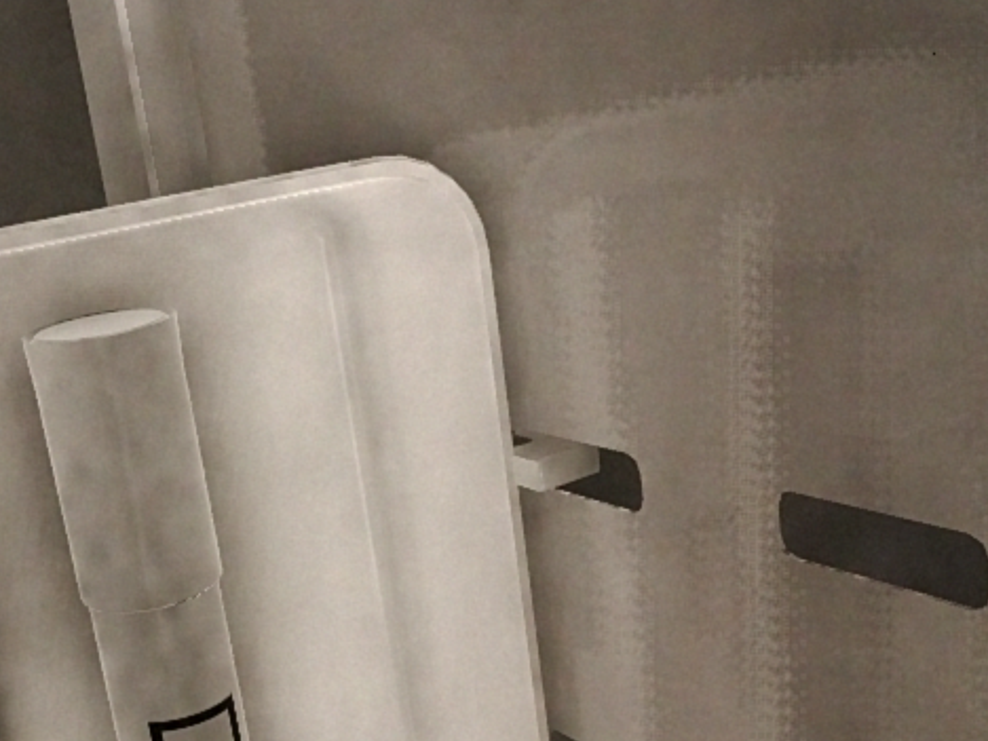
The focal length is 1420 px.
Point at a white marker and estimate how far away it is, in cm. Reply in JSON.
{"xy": [176, 727], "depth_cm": 16.6}
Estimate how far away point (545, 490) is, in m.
0.168
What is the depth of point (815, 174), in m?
0.121
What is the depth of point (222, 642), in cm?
16.9
